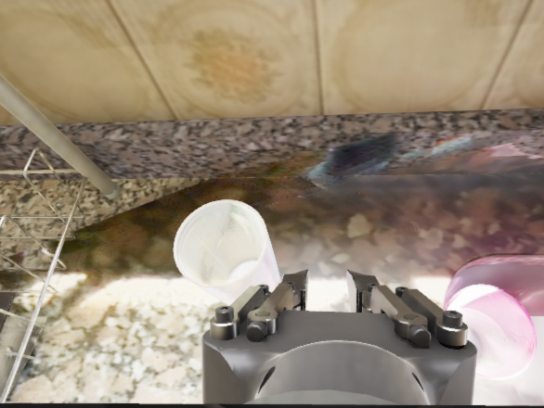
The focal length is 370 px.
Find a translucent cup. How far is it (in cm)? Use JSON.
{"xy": [224, 249], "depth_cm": 33.5}
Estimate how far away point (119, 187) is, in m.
0.428
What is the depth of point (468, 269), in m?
0.385
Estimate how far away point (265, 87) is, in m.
0.337
